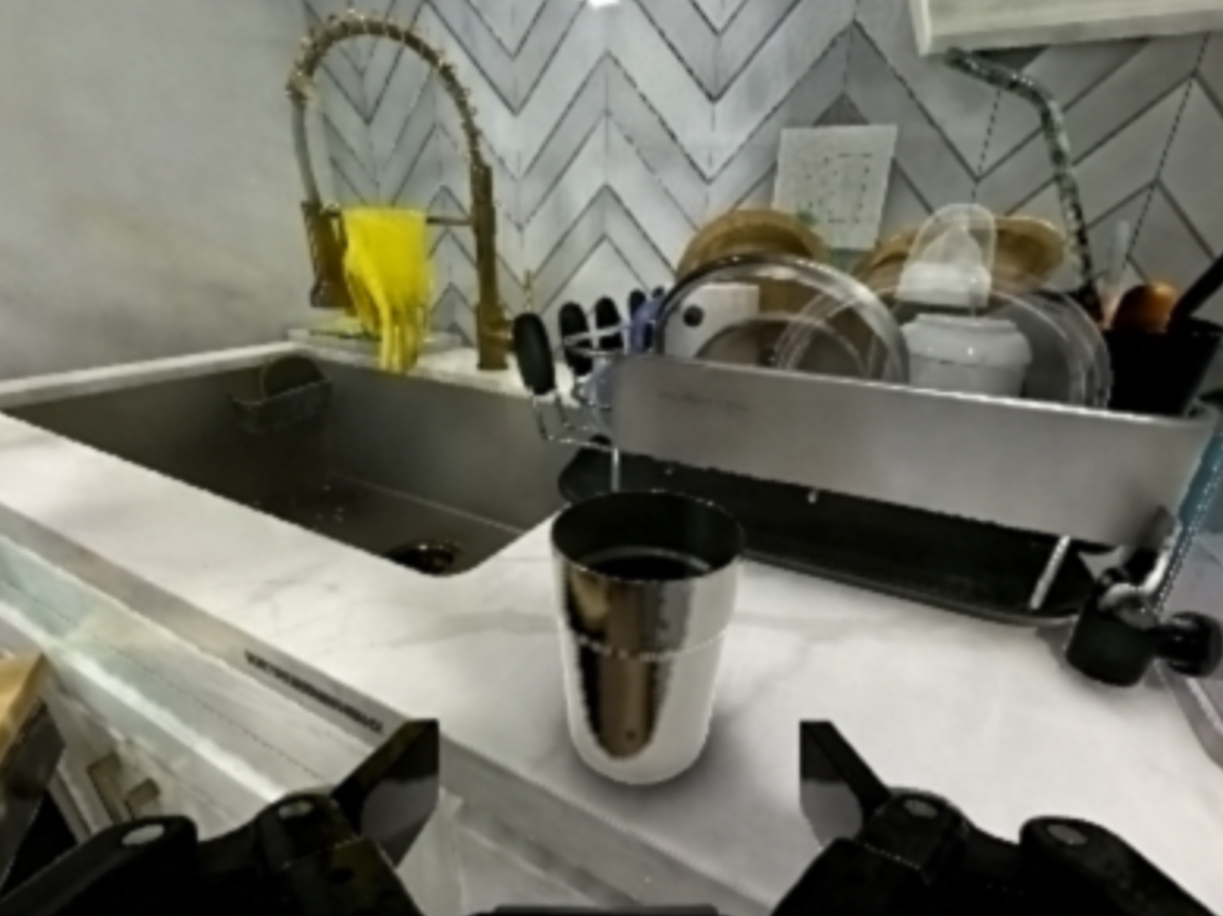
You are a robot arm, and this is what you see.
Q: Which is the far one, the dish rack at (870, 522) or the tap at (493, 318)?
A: The tap.
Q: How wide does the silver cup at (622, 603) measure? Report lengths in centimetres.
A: Approximately 5.7 cm.
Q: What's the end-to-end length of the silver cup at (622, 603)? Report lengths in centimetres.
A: Approximately 11.2 cm.
